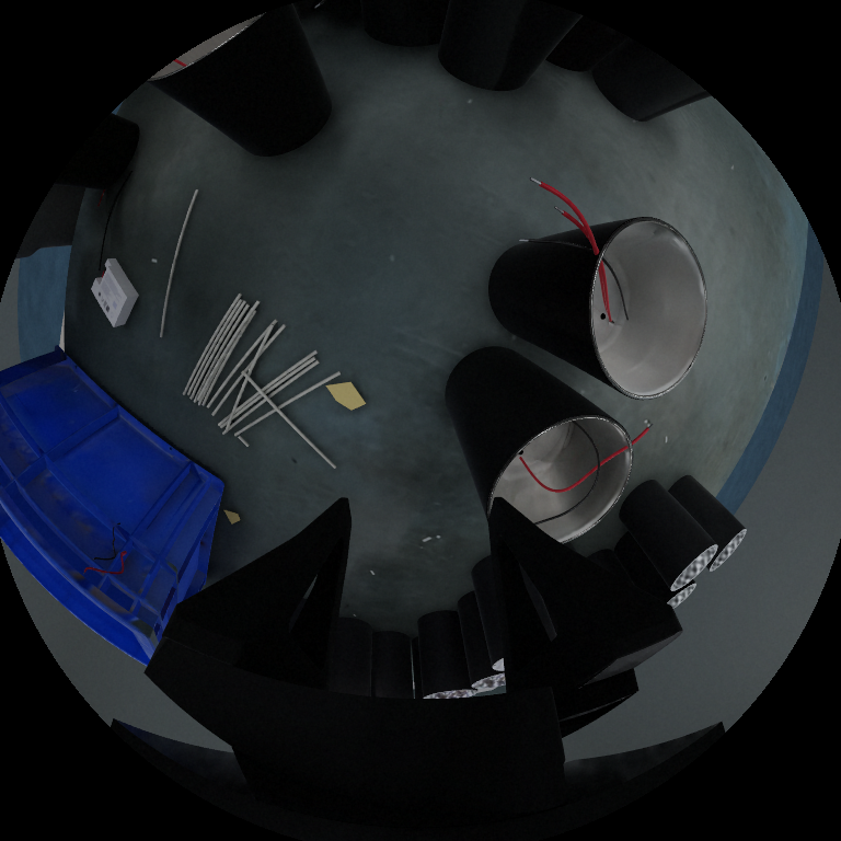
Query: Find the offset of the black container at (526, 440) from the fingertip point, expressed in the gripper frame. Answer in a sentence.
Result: For the jaws to reach the black container at (526, 440), they need to travel 1.9 in to the right, 0.4 in up and 1.3 in forward.
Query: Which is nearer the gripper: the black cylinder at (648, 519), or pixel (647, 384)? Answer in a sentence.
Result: Between the black cylinder at (648, 519) and pixel (647, 384), the end effector is closest to pixel (647, 384).
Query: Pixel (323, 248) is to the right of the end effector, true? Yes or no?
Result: no
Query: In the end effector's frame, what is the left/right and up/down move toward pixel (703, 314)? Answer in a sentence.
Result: The in-plane displacement from the gripper axis to pixel (703, 314) amounts to 6.4 in to the right and 3.3 in up.
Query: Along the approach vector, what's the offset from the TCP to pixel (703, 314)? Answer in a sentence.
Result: Moving straight along its axis, the tool tip reaches the level of pixel (703, 314) after 1.7 in.
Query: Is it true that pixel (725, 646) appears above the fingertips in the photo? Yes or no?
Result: No.
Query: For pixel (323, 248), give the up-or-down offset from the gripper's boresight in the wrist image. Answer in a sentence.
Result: The vertical component of pixel (323, 248)'s offset from the gripper axis, in the wrist image, is 4.4 in up.
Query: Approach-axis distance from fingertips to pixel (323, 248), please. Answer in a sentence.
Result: The gripper's remaining advance to be level with pixel (323, 248) is 7.2 in.
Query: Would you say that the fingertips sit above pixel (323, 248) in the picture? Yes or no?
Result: No.
